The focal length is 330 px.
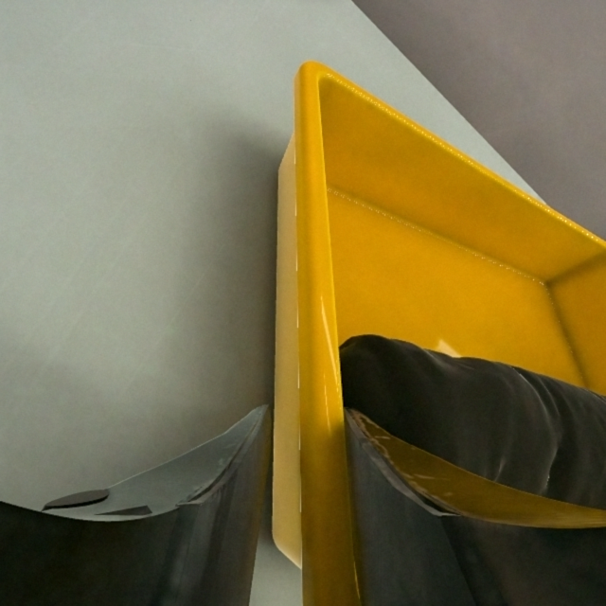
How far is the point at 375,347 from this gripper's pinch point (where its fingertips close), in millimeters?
43

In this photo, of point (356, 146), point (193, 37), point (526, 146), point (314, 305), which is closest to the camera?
point (314, 305)

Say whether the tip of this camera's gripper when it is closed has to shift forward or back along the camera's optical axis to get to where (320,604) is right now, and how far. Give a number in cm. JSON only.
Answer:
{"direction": "back", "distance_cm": 3.5}

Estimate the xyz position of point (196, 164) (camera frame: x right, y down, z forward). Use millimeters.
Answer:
(-63, -82, 196)

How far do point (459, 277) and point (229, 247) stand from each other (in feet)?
0.684

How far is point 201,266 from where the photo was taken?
0.170 metres

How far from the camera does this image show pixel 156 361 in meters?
0.140

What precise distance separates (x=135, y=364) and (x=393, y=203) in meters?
0.217

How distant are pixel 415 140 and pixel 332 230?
80 millimetres

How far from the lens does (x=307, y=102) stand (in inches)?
6.31

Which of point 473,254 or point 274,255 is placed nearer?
point 274,255

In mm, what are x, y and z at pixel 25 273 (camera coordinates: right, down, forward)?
(-109, -12, 129)

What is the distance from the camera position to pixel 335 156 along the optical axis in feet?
0.742

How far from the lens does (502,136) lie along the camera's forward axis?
1.826 feet

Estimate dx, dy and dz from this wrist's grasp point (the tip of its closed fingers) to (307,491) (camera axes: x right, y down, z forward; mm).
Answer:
(1, 16, -23)

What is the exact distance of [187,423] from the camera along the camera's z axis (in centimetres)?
13.7

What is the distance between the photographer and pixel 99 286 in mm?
141

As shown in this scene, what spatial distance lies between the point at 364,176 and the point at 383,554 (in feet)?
0.757

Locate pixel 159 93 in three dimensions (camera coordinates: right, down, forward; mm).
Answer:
(-89, -130, 205)

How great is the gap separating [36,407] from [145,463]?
0.042 meters

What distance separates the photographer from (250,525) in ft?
0.254

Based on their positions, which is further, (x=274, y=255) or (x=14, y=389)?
(x=274, y=255)

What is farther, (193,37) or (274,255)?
(193,37)

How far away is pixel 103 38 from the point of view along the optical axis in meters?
0.200

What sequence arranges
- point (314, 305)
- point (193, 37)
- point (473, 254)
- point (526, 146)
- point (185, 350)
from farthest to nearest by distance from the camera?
1. point (526, 146)
2. point (473, 254)
3. point (193, 37)
4. point (185, 350)
5. point (314, 305)

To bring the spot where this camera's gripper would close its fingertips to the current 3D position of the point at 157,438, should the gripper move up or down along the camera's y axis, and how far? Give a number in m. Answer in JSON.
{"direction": "down", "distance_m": 0.019}
